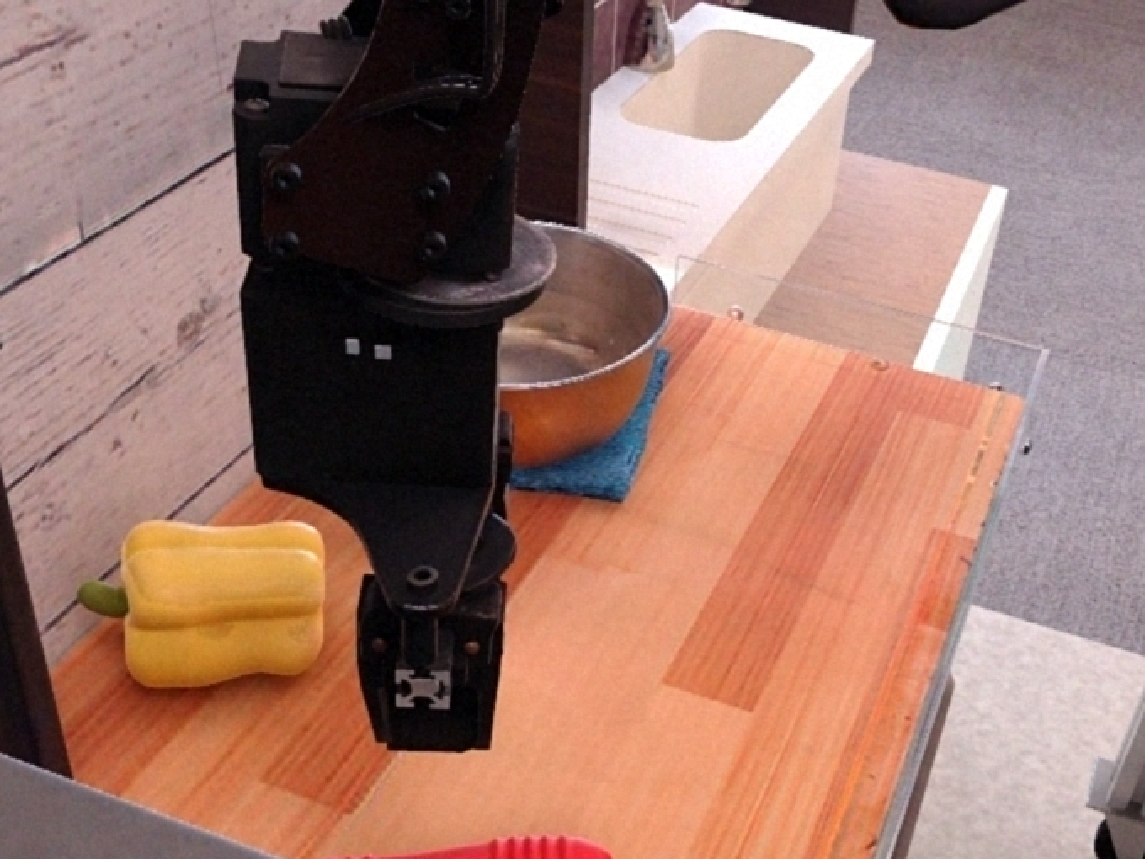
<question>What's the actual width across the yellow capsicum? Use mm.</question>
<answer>48</answer>
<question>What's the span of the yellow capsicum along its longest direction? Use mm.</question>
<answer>69</answer>
